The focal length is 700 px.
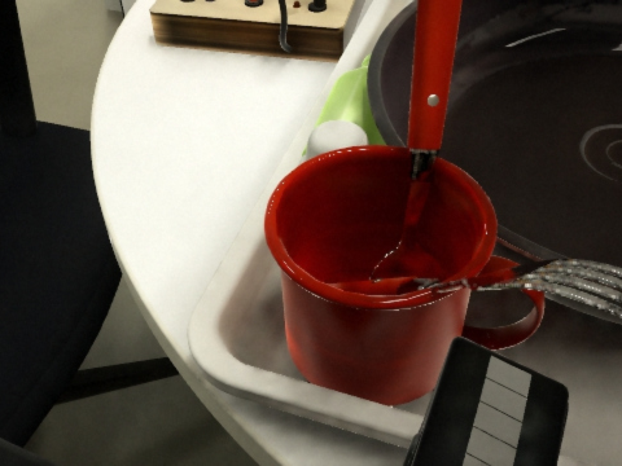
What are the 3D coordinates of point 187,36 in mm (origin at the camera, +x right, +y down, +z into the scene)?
(-94, -149, 525)

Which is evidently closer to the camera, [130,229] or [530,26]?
[130,229]

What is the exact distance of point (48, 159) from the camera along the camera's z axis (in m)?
0.861

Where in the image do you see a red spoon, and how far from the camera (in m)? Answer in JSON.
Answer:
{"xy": [437, 43], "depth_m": 0.284}

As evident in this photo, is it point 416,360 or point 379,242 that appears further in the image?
point 379,242

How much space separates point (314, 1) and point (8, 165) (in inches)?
20.66

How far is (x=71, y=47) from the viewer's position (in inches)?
77.29

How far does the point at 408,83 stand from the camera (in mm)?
441

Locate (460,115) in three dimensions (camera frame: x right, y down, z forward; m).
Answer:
(0.095, -0.075, 0.448)

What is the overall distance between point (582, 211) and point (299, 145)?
15.8 cm

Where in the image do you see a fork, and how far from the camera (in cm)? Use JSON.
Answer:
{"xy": [529, 277], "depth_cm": 20.6}

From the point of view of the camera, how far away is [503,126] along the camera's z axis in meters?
0.439

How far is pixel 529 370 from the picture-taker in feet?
0.311

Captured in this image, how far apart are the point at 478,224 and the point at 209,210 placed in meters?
0.177

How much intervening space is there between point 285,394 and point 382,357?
0.042 meters

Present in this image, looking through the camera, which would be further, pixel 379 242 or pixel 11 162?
pixel 11 162

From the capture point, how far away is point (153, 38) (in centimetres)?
54.6

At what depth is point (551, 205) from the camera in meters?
0.387

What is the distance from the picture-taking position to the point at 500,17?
0.488 meters
